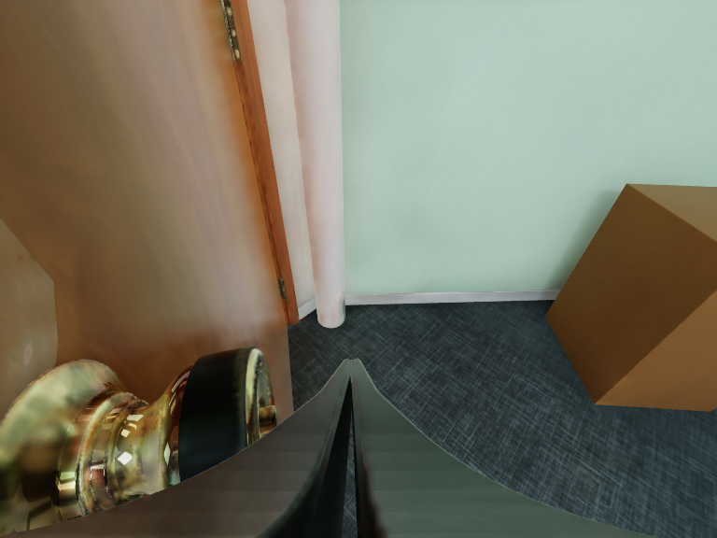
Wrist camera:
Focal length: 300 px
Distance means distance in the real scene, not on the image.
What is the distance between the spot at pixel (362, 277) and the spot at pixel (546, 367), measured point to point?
Best guess: 82.0 centimetres.
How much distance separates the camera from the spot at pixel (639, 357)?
It's about 90.2 centimetres away.
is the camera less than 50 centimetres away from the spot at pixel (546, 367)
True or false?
false
